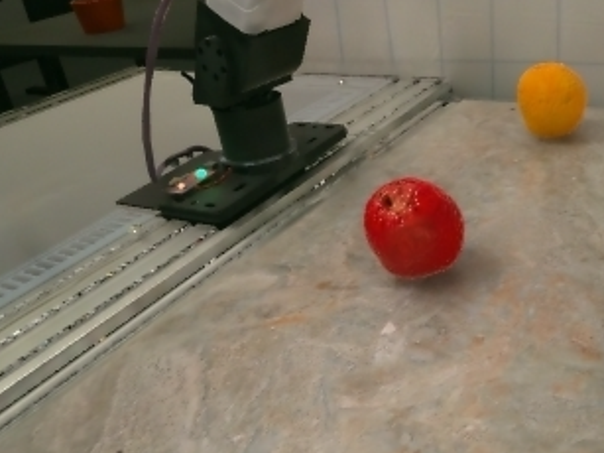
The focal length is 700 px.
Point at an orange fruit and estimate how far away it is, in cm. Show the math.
Pixel: (565, 91)
Endpoints: (552, 63), (552, 137)
Size in pixels = 137 - 63 = 74 px
Physical size ~ 6.8 cm
Distance = focal length * physical size / size in pixels = 700 * 6.8 / 74 = 64.3 cm
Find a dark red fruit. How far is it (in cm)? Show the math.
Pixel: (418, 235)
Endpoints: (391, 181), (436, 271)
Size in pixels = sqrt((436 - 391)**2 + (271 - 181)**2) = 101 px
Physical size ~ 6.5 cm
Distance = focal length * physical size / size in pixels = 700 * 6.5 / 101 = 45.0 cm
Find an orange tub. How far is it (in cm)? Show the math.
Pixel: (91, 20)
Endpoints: (77, 18), (123, 10)
Size in pixels = sqrt((123 - 77)**2 + (18 - 10)**2) = 47 px
Physical size ~ 8.9 cm
Distance = focal length * physical size / size in pixels = 700 * 8.9 / 47 = 132.6 cm
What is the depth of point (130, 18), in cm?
153.5
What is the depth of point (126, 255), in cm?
55.1
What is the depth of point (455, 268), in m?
0.477
